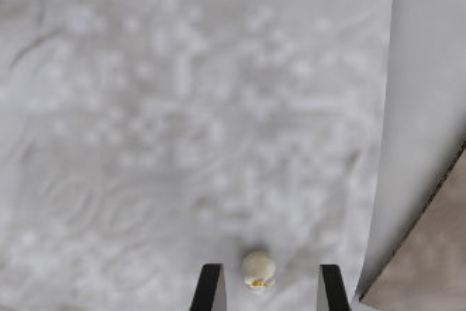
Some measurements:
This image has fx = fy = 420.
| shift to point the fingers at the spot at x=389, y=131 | right 0.04 m, up 0.05 m |
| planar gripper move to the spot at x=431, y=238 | right 0.06 m, up 0.01 m |
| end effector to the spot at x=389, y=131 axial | 0.02 m |
